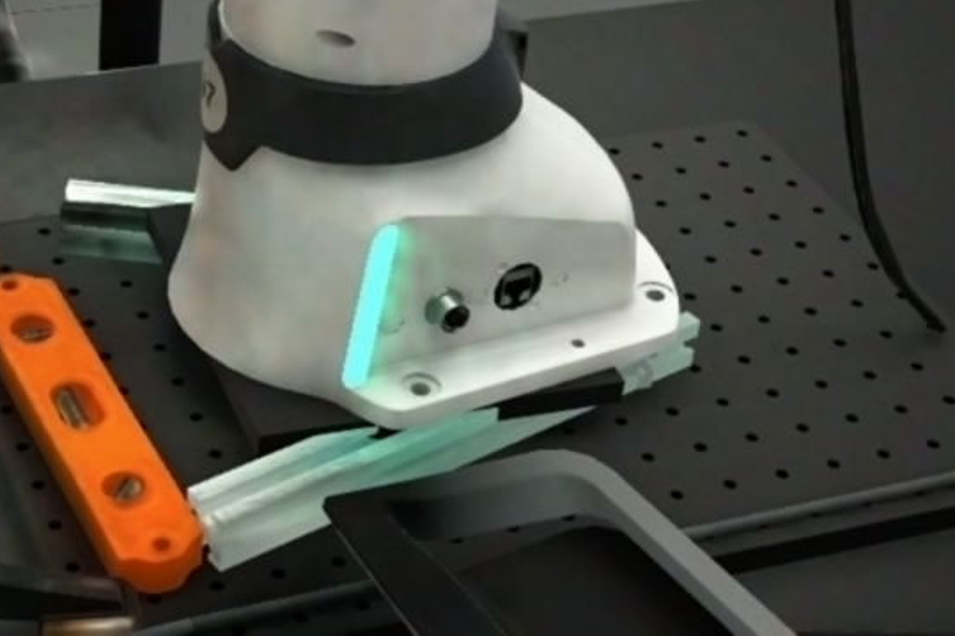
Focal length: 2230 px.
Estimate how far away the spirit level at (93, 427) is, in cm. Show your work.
Physical size ≈ 4.0 cm
Opposite edges: (44, 456), (128, 408)
Size in pixels = √((128 − 44)² + (456 − 408)²) = 97 px
Distance = focal length × physical size / size in pixels = 2230 × 4.0 / 97 = 92.0 cm
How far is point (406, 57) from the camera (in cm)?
85.3
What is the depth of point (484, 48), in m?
0.88
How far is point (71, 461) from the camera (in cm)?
89.4
